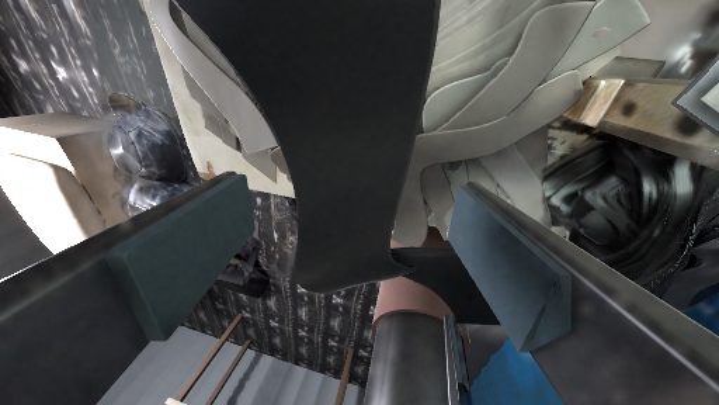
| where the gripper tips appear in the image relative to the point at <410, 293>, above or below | above |
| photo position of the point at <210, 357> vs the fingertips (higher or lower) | lower |
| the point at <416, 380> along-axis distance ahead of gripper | 105 millimeters |
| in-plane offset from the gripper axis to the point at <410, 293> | 95 millimeters right; 286 millimeters down |
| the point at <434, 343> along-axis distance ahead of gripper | 152 millimeters |
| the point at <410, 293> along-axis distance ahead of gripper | 234 millimeters |
